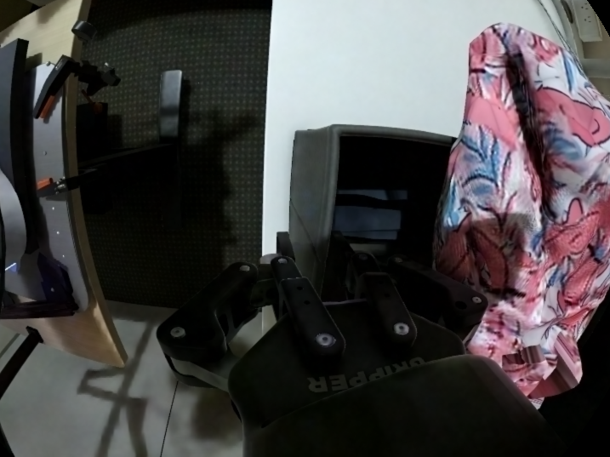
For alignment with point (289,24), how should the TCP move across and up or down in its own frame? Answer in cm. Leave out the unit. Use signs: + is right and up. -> [-0.3, 18.6]
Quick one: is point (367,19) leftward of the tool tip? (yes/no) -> no
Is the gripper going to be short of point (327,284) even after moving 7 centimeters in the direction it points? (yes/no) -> no
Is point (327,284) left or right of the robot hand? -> right
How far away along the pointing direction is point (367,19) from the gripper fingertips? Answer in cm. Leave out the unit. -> 9.7
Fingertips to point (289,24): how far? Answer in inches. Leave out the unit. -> 8.3
